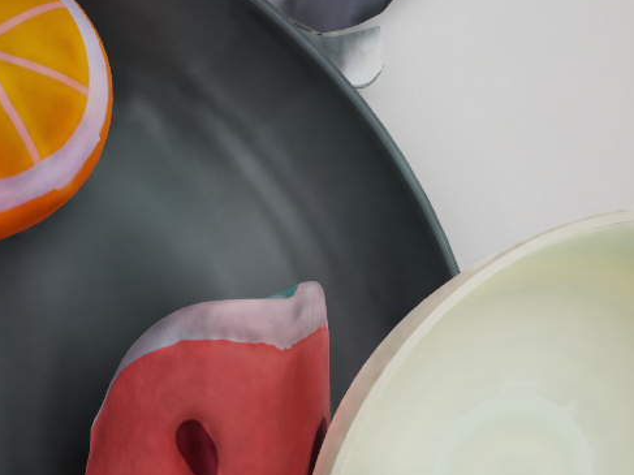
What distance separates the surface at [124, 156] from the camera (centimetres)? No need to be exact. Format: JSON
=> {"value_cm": 21}
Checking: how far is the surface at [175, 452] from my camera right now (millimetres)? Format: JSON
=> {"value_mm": 172}
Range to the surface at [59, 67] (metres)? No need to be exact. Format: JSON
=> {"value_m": 0.17}
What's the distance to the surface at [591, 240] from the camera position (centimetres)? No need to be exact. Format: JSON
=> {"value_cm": 12}
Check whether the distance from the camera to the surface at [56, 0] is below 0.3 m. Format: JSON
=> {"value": true}
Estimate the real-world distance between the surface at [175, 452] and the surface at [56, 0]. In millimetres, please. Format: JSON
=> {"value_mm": 83}
